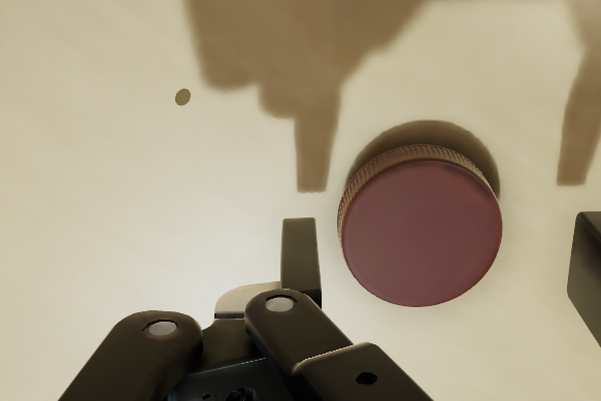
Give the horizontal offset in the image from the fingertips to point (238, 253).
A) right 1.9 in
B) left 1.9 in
B)
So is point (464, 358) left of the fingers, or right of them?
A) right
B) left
A)
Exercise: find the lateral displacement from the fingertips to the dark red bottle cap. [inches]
right 0.1 in
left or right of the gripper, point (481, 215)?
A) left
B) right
B)
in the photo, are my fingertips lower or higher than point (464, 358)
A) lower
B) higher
B)
